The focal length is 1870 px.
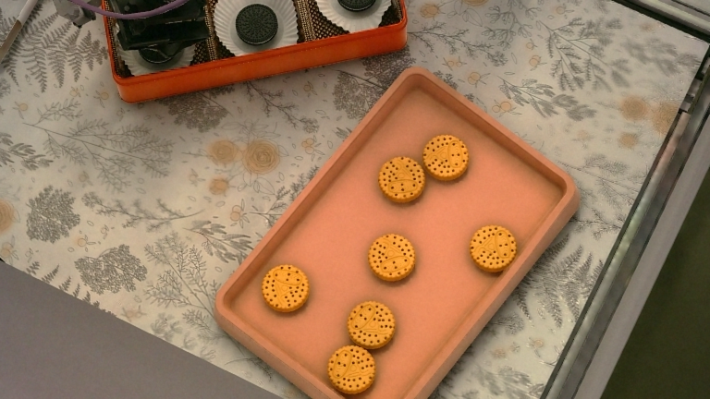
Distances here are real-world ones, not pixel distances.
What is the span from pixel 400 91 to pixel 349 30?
0.101 meters

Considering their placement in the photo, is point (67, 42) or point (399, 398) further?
point (67, 42)

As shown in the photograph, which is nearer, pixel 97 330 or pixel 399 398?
pixel 97 330

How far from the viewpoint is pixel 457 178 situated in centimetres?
198.0

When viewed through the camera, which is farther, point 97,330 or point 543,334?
point 543,334

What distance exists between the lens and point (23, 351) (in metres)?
1.236

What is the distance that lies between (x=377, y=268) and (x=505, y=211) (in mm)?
150

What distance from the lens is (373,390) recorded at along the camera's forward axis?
190.5 cm

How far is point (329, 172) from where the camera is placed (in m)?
1.969

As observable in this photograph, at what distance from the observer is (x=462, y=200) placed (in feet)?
6.468

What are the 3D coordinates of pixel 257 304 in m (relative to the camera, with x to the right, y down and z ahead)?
(-0.101, 0.109, 1.939)

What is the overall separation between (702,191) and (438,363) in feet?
3.335

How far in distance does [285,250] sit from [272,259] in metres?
0.016

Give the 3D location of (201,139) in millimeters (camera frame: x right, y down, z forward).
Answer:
(-166, -65, 2023)

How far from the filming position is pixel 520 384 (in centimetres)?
192.2

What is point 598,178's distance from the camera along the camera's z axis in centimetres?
199.6

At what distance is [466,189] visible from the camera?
197.6cm
